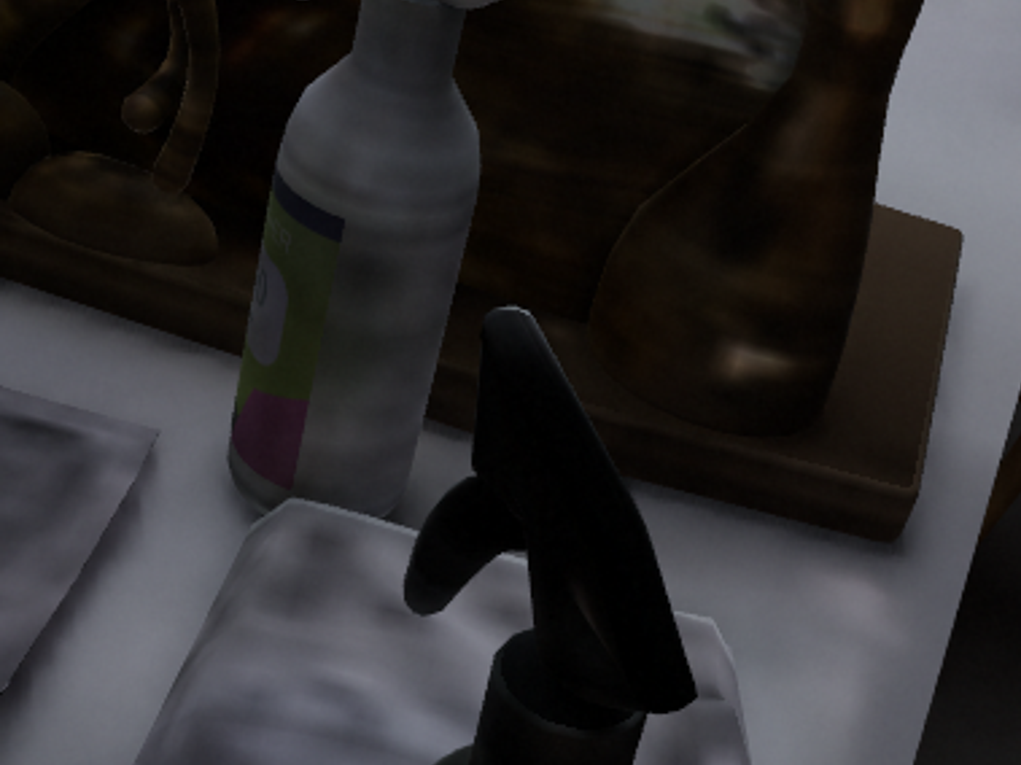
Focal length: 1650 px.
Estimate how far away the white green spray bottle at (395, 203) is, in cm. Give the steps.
Real size: about 6.2 cm
Edge pixels: (275, 173), (471, 223)
Size in pixels = sqrt((471 - 275)^2 + (223 - 173)^2) = 202 px
Depth = focal length * real size / size in pixels = 1650 * 6.2 / 202 = 50.6 cm
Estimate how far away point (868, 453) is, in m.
0.658
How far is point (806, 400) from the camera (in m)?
0.646
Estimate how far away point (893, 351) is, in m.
0.740
